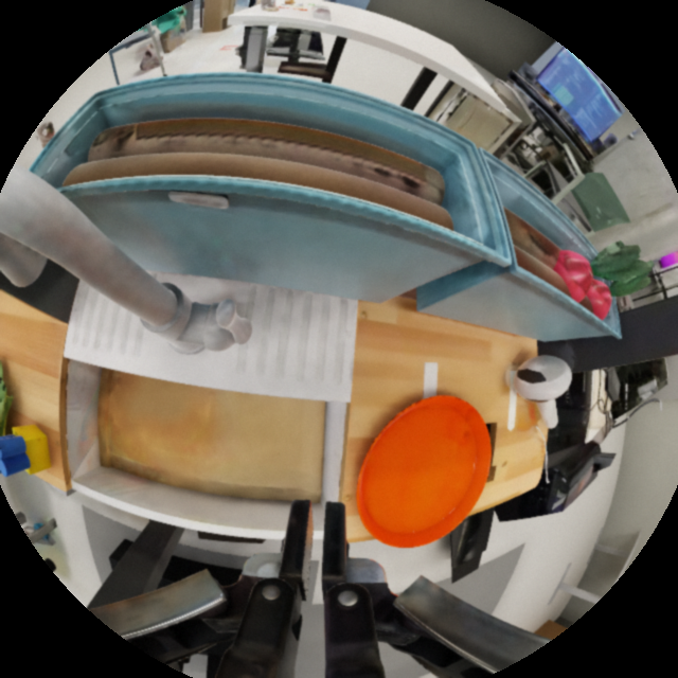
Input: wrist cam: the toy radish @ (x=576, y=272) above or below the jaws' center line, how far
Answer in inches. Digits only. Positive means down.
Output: -4.7
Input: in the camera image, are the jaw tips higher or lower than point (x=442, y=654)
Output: higher
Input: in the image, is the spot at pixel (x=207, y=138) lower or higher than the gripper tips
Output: higher
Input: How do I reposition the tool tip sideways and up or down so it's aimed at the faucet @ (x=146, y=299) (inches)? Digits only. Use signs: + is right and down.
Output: (-3.6, -3.5)
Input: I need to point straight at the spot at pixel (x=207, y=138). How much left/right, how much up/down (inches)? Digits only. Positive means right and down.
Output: (-2.4, -6.9)
